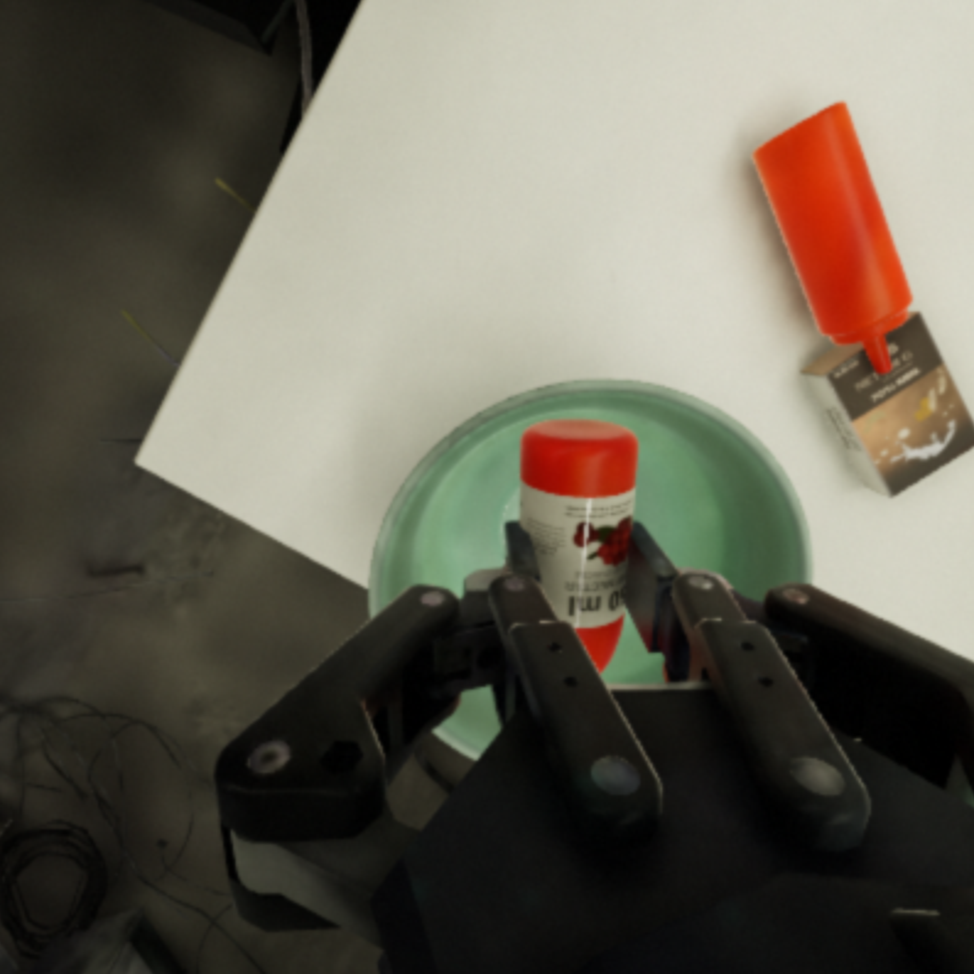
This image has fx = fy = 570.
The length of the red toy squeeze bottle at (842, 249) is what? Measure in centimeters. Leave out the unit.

11.2

